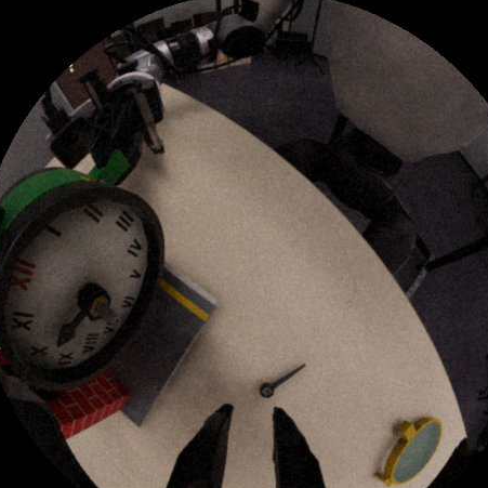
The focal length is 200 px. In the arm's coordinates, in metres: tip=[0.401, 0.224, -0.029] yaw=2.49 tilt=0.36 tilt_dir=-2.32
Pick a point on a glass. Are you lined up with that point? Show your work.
Glass: at (406, 433)
Where the gripper would land: (252, 380)
Gap right in the picture ≈ 0.156 m
Gap up in the picture ≈ -0.082 m
Picture right, in the arm's axes = (cos(yaw), sin(yaw)) = (cos(2.49), sin(2.49)) = (-0.795, 0.606)
Picture up, in the arm's axes = (-sin(yaw), cos(yaw)) = (-0.606, -0.795)
Move = gap right × picture right + gap up × picture up = 0.156 × (-0.795, 0.606) + (-0.082) × (-0.606, -0.795) = (-0.074, 0.160) m
New position = tip + move = (0.401, 0.224) + (-0.074, 0.160) = (0.327, 0.384) m
Distance to move = √((-0.074)² + 0.160²) = 0.176 m
Lined up (within 0.02 m)? 0.176 ≥ 0.02, so no
